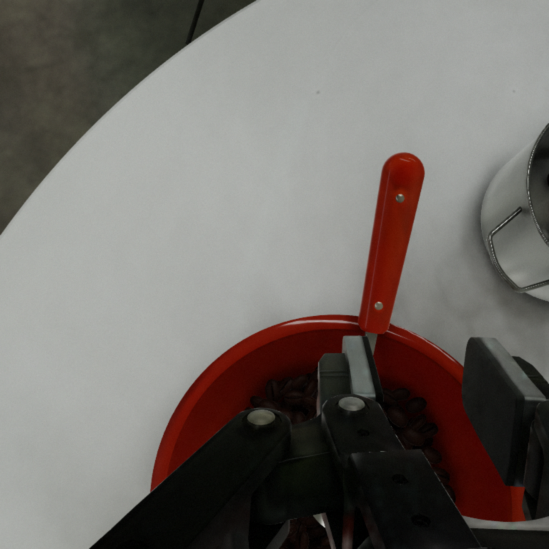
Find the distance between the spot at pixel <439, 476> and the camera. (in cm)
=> 28.6 centimetres
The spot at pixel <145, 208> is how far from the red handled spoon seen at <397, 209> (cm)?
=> 15.2 centimetres
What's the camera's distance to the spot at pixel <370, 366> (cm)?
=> 14.1 centimetres
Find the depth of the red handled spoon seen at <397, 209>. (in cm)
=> 24.8 centimetres
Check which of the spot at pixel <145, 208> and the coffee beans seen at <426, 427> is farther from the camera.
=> The spot at pixel <145, 208>
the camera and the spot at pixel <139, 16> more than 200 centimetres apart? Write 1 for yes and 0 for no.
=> 0
